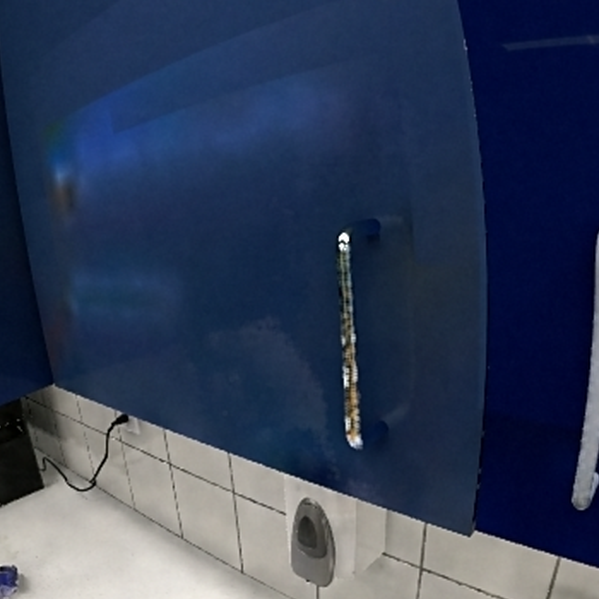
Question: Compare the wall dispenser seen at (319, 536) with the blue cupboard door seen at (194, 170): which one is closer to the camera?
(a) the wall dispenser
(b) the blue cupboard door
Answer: b

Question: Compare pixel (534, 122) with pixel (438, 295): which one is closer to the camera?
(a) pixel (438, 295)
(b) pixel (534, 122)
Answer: b

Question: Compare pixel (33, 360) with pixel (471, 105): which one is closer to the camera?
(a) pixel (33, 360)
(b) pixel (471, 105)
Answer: b

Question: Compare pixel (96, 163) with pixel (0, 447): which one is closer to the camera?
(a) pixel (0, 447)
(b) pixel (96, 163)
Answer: b

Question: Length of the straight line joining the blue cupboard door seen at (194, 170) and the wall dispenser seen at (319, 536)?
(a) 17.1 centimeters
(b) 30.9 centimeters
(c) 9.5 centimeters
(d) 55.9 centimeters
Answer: d

